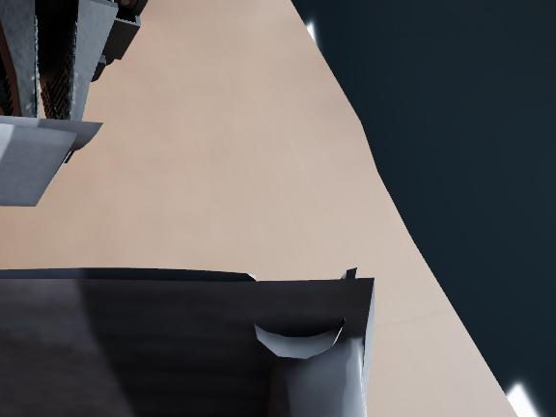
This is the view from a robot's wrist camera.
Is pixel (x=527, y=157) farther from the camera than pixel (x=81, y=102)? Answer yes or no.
Yes
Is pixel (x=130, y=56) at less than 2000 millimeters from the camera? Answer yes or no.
Yes
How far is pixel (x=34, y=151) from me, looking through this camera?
259 millimeters
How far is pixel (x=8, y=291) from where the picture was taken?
73 millimeters
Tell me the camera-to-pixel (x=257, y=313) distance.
74 millimeters
